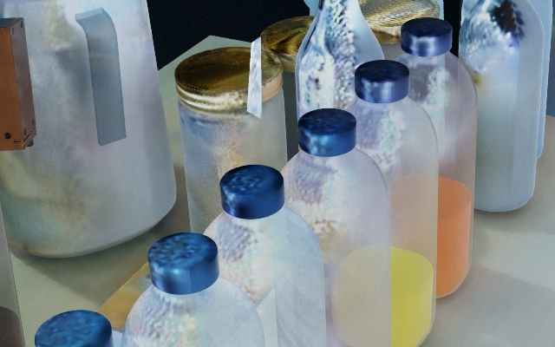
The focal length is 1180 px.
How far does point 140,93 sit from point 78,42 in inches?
3.27

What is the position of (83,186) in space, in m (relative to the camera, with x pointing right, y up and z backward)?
(-0.168, -0.011, -1.022)

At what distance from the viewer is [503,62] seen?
1.01 metres

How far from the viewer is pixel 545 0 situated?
107.2 cm

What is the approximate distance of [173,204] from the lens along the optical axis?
110.9 cm

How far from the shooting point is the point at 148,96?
3.380 ft

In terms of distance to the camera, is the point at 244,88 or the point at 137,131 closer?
the point at 244,88

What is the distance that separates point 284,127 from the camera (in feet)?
3.29

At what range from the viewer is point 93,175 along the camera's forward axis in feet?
3.35

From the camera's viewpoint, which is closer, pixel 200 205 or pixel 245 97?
pixel 245 97

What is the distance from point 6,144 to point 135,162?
26.2cm

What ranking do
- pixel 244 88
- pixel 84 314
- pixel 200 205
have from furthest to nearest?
pixel 200 205 → pixel 244 88 → pixel 84 314

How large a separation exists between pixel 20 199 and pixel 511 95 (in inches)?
17.19

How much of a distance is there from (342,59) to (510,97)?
0.601ft

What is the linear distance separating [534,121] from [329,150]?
35.0 centimetres

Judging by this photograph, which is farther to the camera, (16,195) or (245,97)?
(16,195)

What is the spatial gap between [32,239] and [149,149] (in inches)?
5.15

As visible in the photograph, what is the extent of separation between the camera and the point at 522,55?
1.00 m

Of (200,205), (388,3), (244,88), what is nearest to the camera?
(244,88)

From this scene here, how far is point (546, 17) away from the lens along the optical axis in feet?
3.54

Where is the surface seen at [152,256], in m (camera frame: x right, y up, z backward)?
(-0.069, -0.045, -0.647)

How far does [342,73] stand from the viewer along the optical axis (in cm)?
92.4

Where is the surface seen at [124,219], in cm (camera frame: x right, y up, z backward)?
(-13.7, -4.1, -105.8)
